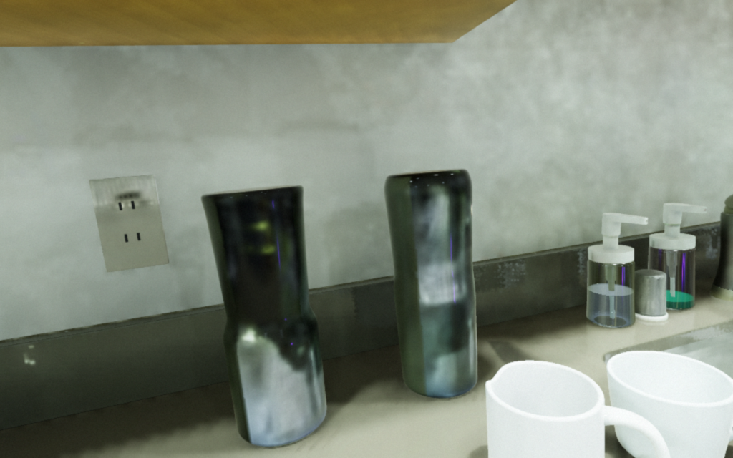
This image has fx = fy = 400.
<question>Is the larger white mug near <535, 428> nearer to the camera than the tall dark container near <275, 308>, or the other way round?</question>
<answer>the larger white mug</answer>
<question>Estimate the true distance between the tall dark container near <275, 308> and the larger white mug near <535, 428>.</question>
<answer>238mm</answer>
<question>Measure how far the spot at <469, 66> and the soap dispenser near <614, 295> are from each other.</question>
<answer>398mm</answer>
